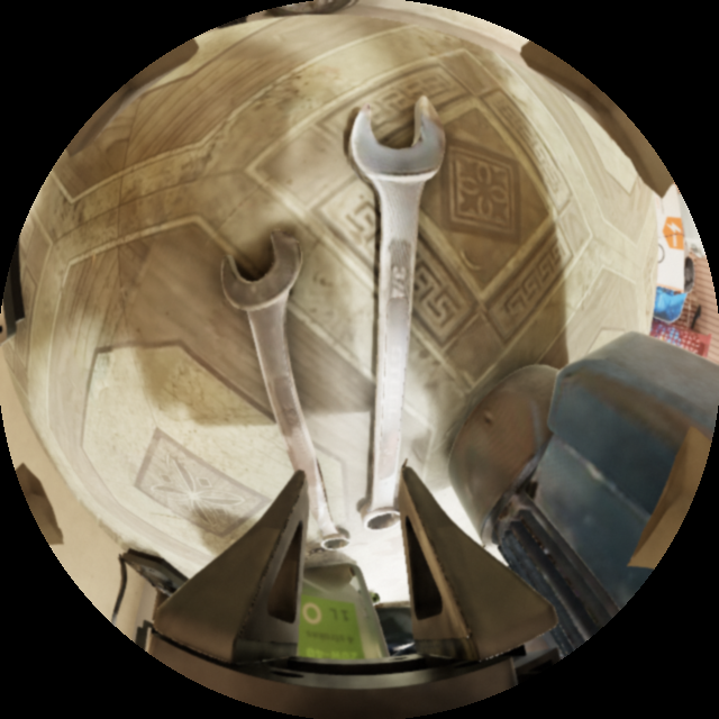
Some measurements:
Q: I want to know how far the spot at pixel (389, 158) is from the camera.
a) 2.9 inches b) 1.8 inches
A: a
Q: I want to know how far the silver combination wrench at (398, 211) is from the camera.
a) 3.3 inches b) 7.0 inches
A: a
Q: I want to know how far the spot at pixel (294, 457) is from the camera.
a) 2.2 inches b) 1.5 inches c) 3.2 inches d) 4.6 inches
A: d
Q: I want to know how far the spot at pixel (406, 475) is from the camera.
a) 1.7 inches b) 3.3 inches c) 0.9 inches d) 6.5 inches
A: b
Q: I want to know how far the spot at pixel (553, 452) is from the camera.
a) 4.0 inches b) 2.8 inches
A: b
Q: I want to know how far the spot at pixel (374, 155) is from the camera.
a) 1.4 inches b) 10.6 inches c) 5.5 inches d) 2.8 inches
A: d
